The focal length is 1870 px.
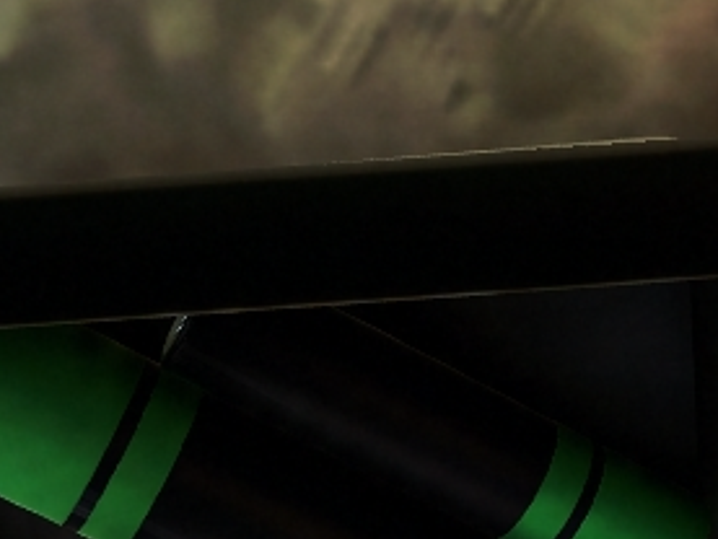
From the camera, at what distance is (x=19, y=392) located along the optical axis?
13.3cm

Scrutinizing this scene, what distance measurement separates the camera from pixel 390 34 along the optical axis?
5.78 inches

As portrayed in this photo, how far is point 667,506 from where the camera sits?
0.142 meters

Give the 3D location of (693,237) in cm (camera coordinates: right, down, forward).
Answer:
(1.8, -0.2, 9.8)

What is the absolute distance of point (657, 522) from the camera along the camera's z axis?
141mm

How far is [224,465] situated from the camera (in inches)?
5.36

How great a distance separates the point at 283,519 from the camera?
0.136 metres

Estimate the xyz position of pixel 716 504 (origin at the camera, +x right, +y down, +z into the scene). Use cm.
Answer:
(2.8, 1.9, 14.7)

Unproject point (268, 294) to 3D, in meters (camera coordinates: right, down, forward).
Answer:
(-0.005, 0.001, 0.099)

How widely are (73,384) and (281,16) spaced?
33mm

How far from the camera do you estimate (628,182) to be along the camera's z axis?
9.7 centimetres

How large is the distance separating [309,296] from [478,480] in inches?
1.73

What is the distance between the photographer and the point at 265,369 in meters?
0.136

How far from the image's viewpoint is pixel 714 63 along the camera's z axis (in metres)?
0.147
